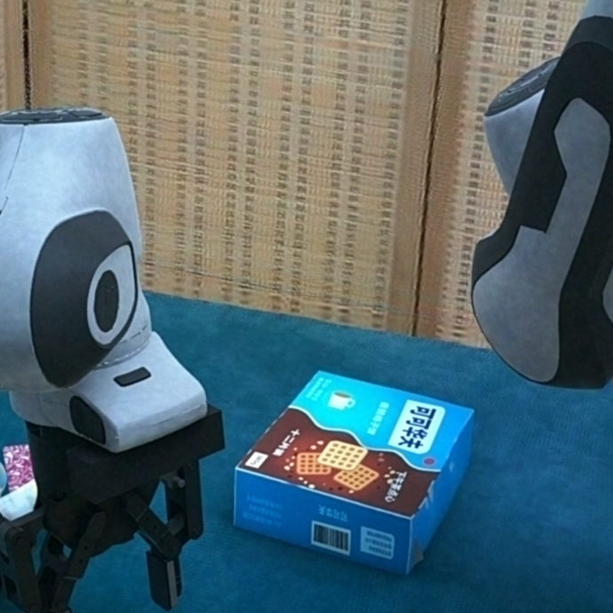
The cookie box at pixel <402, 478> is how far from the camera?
43.6 inches
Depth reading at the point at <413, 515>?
42.1 inches
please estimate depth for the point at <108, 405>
32.1 inches
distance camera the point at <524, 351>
30.0 inches
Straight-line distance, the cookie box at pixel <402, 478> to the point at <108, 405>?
13.9 inches
